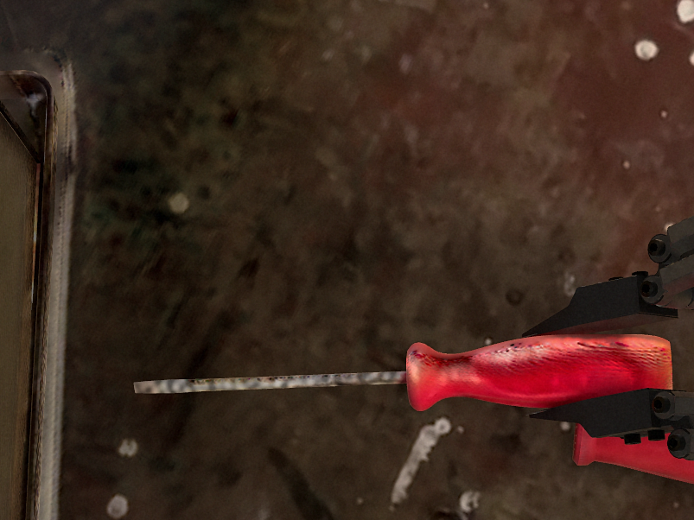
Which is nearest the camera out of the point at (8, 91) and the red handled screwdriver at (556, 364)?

the red handled screwdriver at (556, 364)

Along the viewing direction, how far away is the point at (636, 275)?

about 57.0cm

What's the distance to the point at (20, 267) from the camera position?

about 66.4cm

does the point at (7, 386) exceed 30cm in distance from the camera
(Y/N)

Y

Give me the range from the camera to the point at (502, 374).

about 58.6cm

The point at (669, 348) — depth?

about 58.2cm

